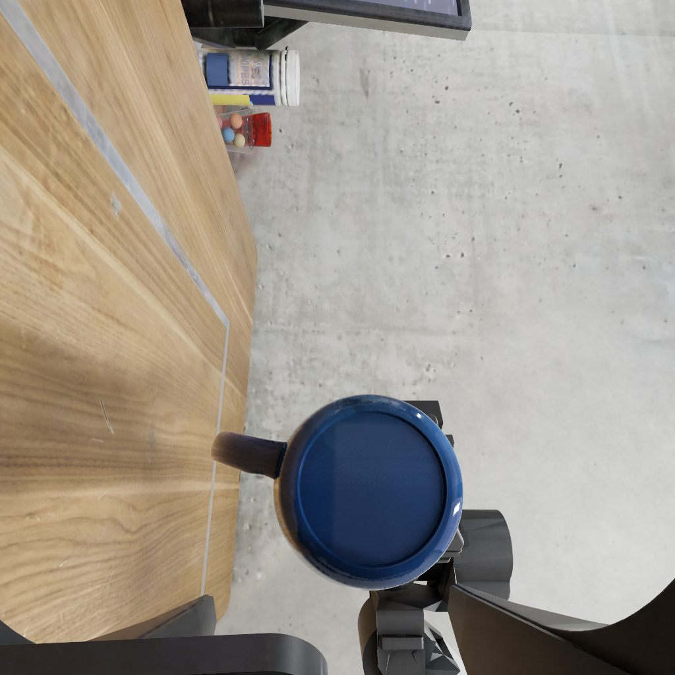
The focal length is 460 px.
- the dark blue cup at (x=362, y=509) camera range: 16.6 cm
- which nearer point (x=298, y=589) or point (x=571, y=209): point (x=298, y=589)
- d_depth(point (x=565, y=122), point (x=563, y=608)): 37.1 cm
